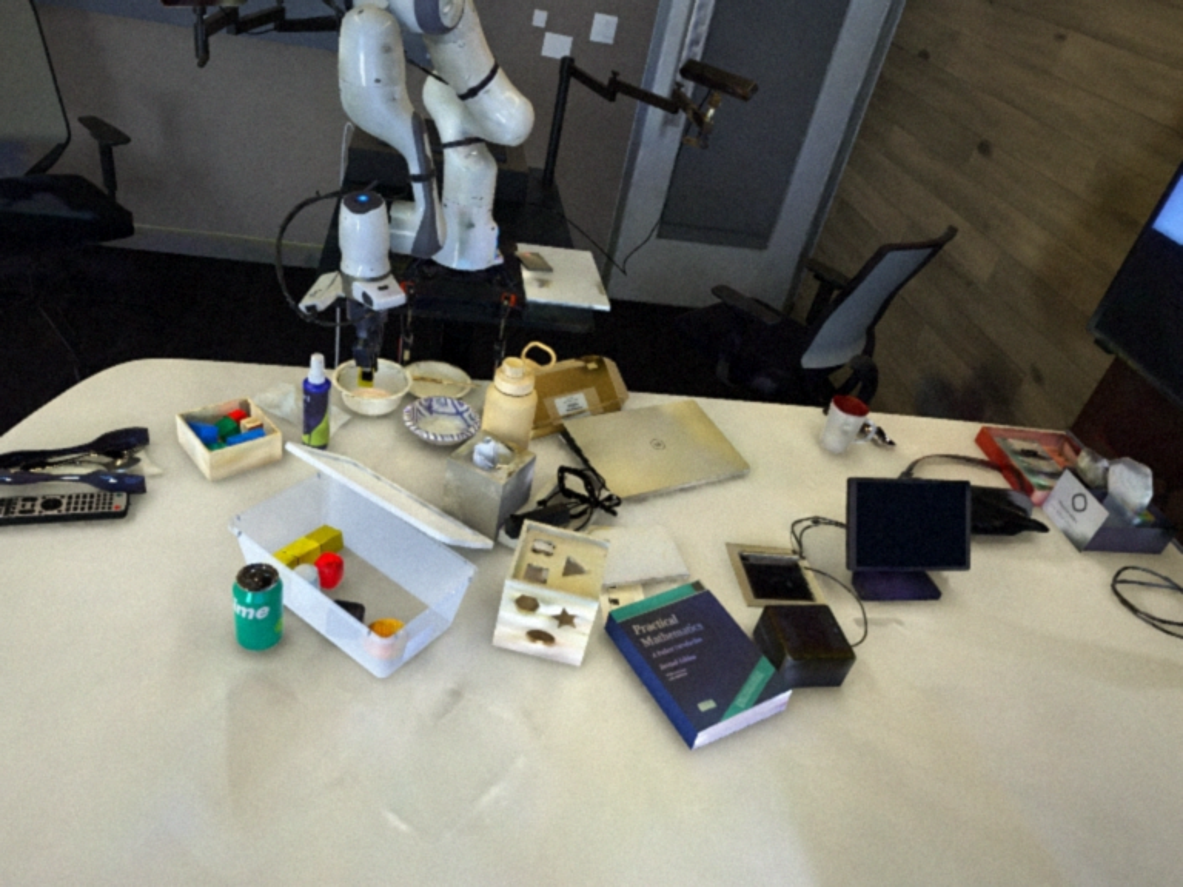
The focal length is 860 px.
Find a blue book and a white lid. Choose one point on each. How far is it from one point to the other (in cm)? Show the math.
Blue book: pixel (717, 686), depth ~ 125.7 cm
White lid: pixel (444, 527), depth ~ 138.1 cm
Difference across the image ~ 47.6 cm
Depth difference = 138.1 - 125.7 = 12.4 cm
Distance = sqrt(difference across the image**2 + depth difference**2) = sqrt(47.6**2 + 12.4**2) = 49.2 cm
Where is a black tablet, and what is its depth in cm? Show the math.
Location: (892, 513)
Edges: (908, 479), (908, 600)
Span in pixels = 600 - 479 = 121 px
True span ~ 22.1 cm
Distance = focal length * true span / span in pixels = 860 * 22.1 / 121 = 157.1 cm
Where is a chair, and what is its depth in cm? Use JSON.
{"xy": [63, 200], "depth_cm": 272.0}
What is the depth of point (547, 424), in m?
1.739
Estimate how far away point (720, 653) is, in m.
1.307
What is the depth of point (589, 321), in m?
1.892
